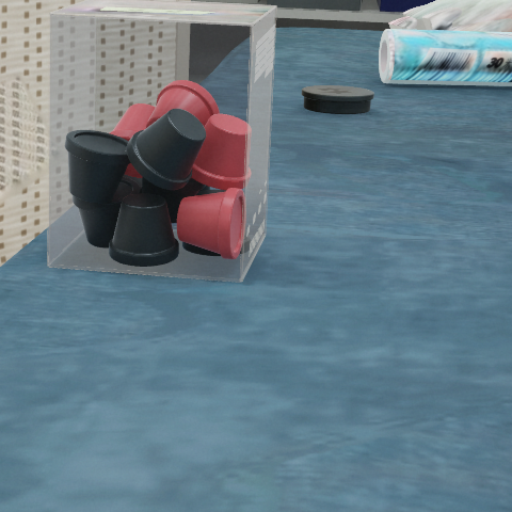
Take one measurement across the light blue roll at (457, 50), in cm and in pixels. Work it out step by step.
Actual size ≈ 4.4 cm
Edge pixels: (457, 85), (458, 31)
Size in the image = √((458 - 457)² + (85 - 31)²) = 54 px
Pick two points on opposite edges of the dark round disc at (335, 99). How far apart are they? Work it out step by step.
Actual size ≈ 4.8 cm
Edge pixels: (304, 99), (370, 99)
Size in the image = 370 - 304 = 66 px
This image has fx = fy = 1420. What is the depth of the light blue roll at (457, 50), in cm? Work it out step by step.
Distance = focal length · actual size / size in the image = 1420 · 4.4 / 54 = 115.7 cm
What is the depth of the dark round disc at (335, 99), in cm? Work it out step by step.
Distance = focal length · actual size / size in the image = 1420 · 4.8 / 66 = 103.3 cm
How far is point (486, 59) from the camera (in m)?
1.158
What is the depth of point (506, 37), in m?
1.165
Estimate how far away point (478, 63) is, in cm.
115.9
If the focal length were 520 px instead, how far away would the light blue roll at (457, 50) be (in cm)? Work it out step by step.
Distance = focal length · actual size / size in the image = 520 · 4.4 / 54 = 42.4 cm
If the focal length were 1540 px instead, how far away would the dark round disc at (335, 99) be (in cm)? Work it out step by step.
Distance = focal length · actual size / size in the image = 1540 · 4.8 / 66 = 112.0 cm
